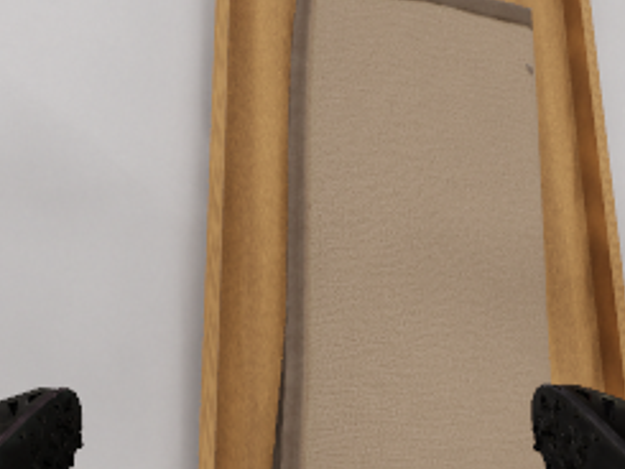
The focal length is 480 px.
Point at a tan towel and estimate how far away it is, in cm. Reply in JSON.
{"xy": [373, 398], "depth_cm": 26.9}
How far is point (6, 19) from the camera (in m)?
0.29
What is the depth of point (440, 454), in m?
0.27
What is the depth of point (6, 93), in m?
0.29
